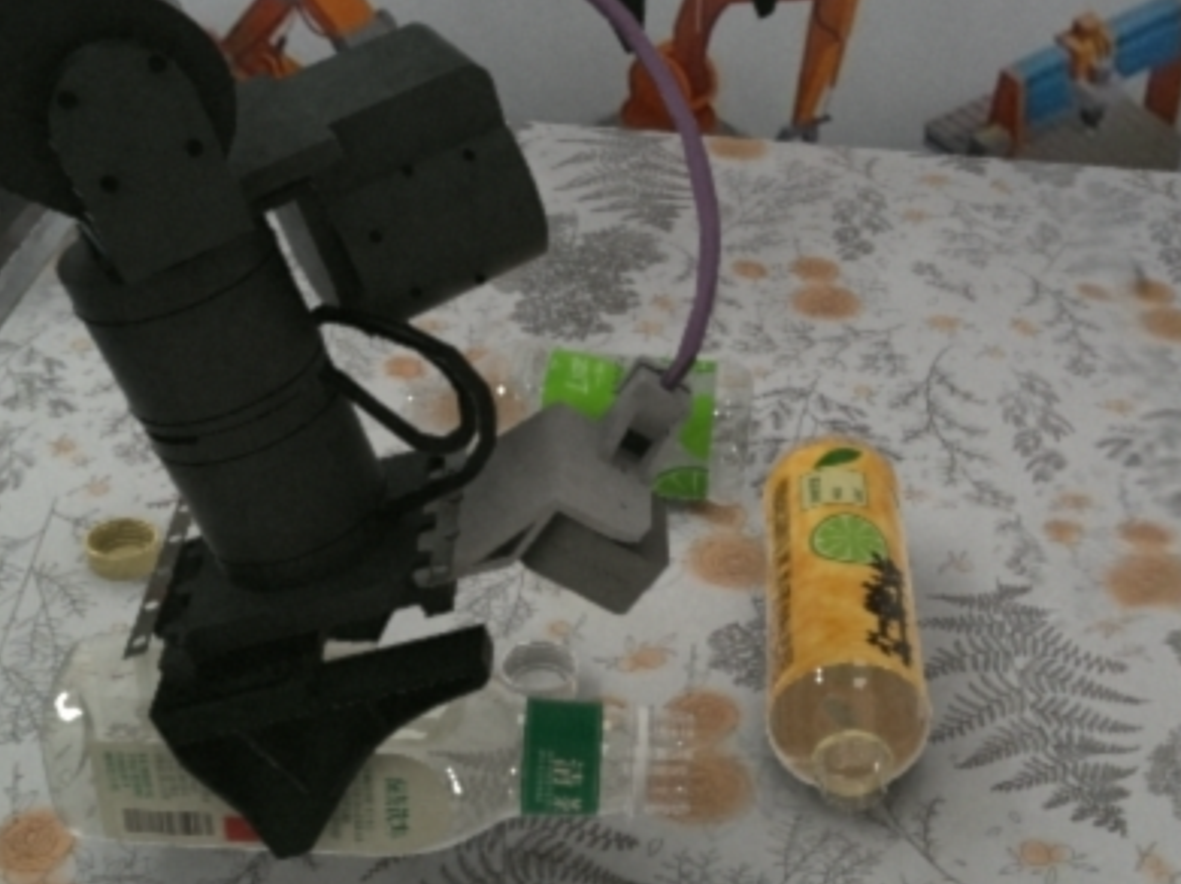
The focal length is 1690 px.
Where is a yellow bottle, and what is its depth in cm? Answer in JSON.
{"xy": [837, 582], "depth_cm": 66.8}
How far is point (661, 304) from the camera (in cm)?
96.2
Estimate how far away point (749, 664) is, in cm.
72.2
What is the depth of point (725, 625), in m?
0.74
